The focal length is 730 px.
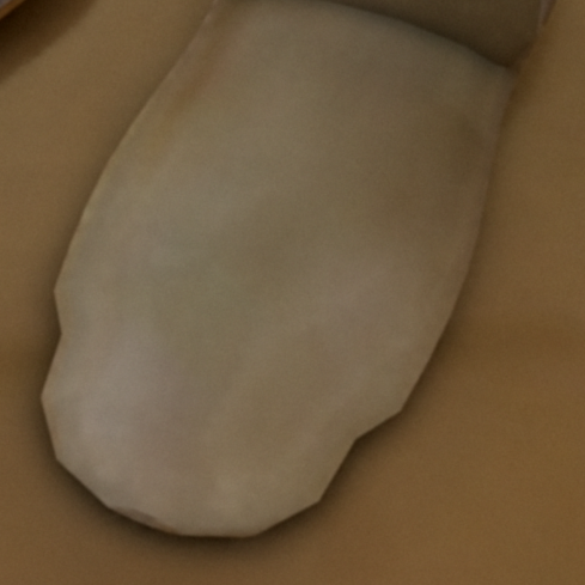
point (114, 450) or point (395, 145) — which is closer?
point (114, 450)

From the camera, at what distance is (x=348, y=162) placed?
5.60 inches

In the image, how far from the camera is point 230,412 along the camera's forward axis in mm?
106

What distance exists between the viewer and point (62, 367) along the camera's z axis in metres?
0.110

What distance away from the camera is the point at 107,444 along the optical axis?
10.1 centimetres

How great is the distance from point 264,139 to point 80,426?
2.60 inches

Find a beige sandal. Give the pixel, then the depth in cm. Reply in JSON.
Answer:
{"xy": [197, 367], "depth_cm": 11.0}

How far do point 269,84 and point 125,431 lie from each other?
0.268 ft

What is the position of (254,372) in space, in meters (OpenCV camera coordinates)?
(-0.006, 0.012, 0.111)

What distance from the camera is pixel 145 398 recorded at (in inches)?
4.13

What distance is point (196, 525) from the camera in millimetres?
99

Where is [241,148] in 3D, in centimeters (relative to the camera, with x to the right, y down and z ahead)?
(-1.0, -2.6, 14.0)

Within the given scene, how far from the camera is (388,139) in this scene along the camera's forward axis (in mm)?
150

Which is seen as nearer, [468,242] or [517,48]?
[468,242]

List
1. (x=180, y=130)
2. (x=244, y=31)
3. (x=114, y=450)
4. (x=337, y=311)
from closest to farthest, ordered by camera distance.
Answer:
(x=114, y=450) < (x=337, y=311) < (x=180, y=130) < (x=244, y=31)

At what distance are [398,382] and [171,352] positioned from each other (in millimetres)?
37

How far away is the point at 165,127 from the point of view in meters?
0.146
